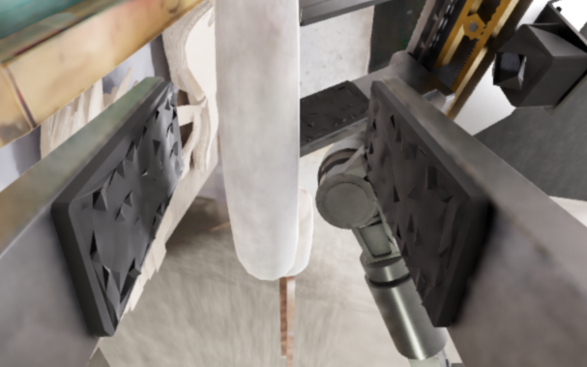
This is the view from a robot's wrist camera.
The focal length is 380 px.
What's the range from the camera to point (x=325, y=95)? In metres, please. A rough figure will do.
Point (x=325, y=95) sits about 0.17 m away.
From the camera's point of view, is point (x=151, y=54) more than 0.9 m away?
no
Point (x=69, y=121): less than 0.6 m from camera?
yes
